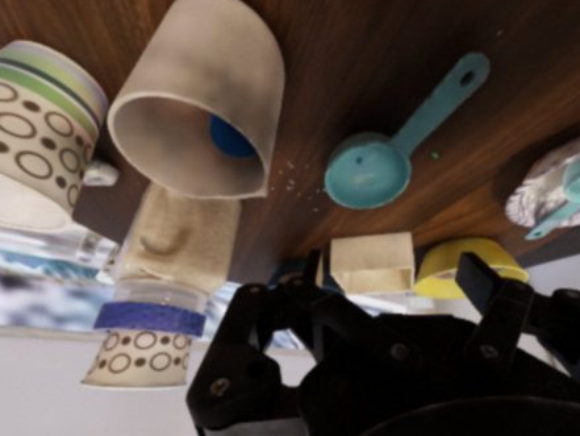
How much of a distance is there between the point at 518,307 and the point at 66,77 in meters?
0.31

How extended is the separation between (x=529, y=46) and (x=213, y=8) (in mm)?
206

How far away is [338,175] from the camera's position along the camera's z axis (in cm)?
27.5

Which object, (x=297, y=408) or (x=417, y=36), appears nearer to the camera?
(x=297, y=408)

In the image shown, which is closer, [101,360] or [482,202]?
[101,360]

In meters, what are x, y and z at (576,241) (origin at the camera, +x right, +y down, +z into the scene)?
(1.218, 0.096, 0.854)

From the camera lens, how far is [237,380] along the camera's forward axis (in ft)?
0.22

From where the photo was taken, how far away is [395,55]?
0.19 m

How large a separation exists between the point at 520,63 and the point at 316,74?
0.496 feet

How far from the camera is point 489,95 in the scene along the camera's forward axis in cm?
19.8

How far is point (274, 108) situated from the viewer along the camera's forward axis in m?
0.18

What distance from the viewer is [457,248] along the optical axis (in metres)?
0.35

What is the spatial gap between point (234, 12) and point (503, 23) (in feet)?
0.55

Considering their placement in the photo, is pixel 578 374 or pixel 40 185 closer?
pixel 578 374

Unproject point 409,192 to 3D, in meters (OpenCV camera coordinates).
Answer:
(0.157, -0.029, 0.307)

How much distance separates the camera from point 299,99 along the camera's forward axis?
0.24 meters

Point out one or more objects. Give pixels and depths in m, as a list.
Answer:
- teal measuring scoop (389,167): 0.262 m
- clear jar (180,254): 0.289 m
- patterned cup (8,150): 0.192 m
- blue ring (119,315): 0.263 m

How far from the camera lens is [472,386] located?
56 millimetres
